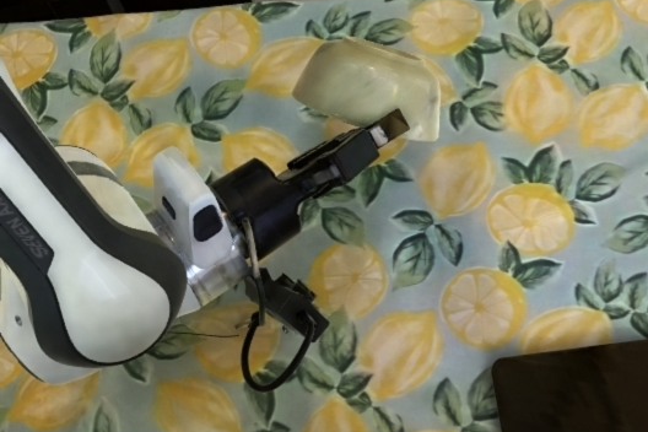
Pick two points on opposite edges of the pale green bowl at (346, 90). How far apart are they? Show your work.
Real size ≈ 12.7 cm
Opposite edges: (305, 67), (439, 105)
Apparent size = sqrt((439 - 305)^2 + (105 - 67)^2) = 139 px
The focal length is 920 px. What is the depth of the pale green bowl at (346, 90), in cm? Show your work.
Distance from the camera = focal length * real size / apparent size = 920 * 12.7 / 139 = 84.1 cm
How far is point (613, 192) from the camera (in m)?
0.893
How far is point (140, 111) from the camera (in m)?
0.943
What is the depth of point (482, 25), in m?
0.991
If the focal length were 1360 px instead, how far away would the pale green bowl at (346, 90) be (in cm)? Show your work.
Distance from the camera = focal length * real size / apparent size = 1360 * 12.7 / 139 = 124.3 cm
